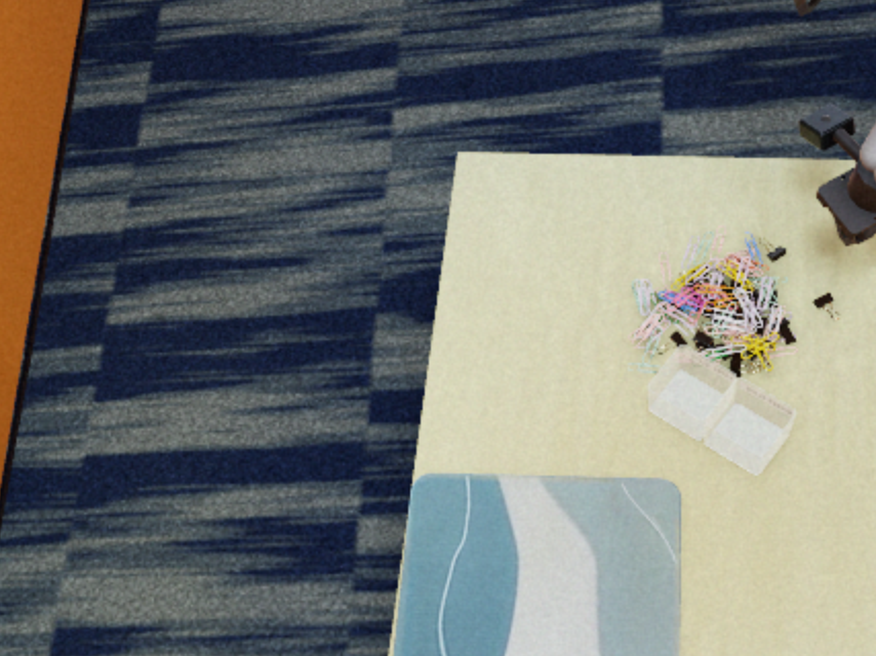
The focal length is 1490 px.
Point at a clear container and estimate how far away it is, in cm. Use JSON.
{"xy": [714, 413], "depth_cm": 162.1}
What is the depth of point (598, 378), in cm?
171.1
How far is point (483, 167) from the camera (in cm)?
186.5
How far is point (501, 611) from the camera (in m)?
1.606
